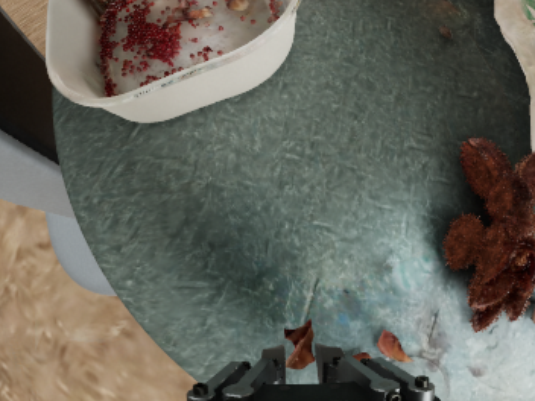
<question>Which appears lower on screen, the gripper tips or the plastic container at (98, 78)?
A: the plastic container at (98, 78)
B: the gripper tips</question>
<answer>B: the gripper tips</answer>
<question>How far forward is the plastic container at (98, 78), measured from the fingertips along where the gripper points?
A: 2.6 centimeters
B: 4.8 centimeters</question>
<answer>B: 4.8 centimeters</answer>
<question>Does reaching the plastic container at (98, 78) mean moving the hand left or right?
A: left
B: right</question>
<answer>A: left</answer>
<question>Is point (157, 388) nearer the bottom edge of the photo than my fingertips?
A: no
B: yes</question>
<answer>B: yes</answer>
